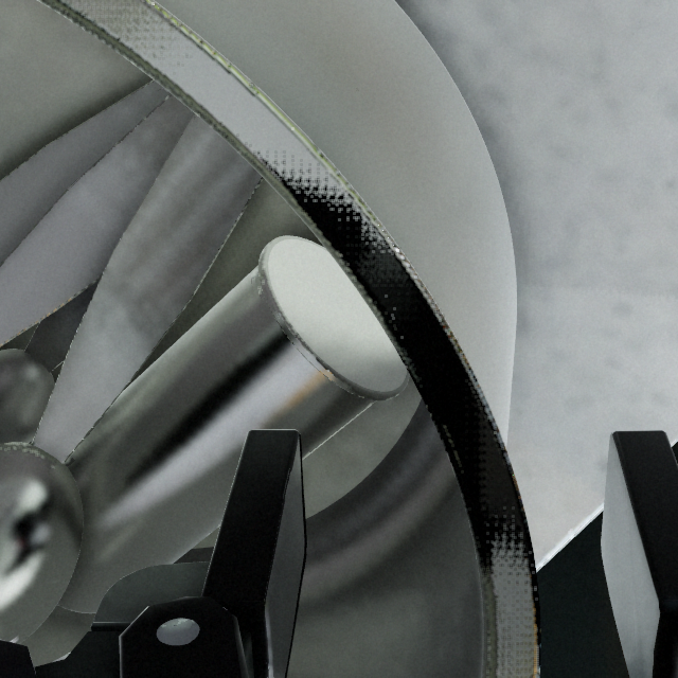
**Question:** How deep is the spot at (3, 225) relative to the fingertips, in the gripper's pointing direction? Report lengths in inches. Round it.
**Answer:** That'd be 2 in.

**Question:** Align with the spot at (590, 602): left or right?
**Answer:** For the spot at (590, 602), it's right.

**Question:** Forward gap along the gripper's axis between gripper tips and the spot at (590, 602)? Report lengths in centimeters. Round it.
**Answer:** The spot at (590, 602): 23 cm.

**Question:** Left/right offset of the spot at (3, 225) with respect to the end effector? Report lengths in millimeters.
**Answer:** Estimate: 82 mm left.

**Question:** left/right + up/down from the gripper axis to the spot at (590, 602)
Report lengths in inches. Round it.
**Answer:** Go 3 in right and 8 in down.

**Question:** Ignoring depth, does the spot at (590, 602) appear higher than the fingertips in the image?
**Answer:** No.

